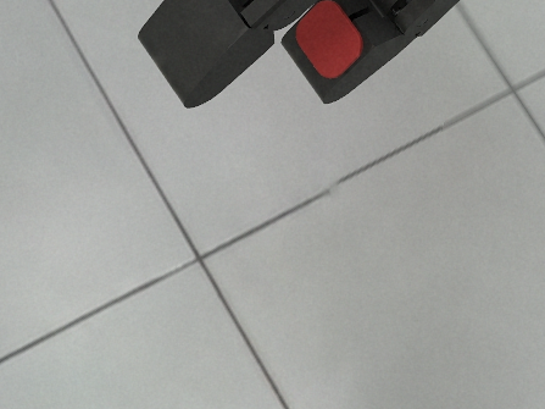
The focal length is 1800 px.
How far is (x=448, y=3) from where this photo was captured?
2.854ft

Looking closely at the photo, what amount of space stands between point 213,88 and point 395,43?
132 mm

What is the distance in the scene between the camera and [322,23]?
0.878m

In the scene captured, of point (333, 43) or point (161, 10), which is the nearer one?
point (161, 10)

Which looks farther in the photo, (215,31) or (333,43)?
(333,43)

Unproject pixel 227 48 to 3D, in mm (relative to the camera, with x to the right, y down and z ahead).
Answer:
(-19, -66, 754)

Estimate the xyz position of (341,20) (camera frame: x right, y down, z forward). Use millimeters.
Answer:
(34, -89, 872)

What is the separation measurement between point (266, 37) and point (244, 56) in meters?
0.013

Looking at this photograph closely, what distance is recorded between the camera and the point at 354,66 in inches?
34.41

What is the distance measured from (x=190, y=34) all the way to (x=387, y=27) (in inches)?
5.60

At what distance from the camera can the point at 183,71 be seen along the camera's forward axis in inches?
30.40

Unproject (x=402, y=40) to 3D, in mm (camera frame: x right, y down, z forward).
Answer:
(64, -80, 885)

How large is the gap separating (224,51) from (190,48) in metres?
0.019

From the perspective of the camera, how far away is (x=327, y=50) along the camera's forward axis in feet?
2.882

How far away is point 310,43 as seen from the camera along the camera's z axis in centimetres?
88.3

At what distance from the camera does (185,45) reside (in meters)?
0.768

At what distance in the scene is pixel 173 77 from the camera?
30.57 inches

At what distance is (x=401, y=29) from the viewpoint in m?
0.872

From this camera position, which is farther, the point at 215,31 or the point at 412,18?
the point at 412,18

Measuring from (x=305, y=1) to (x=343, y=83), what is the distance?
135mm
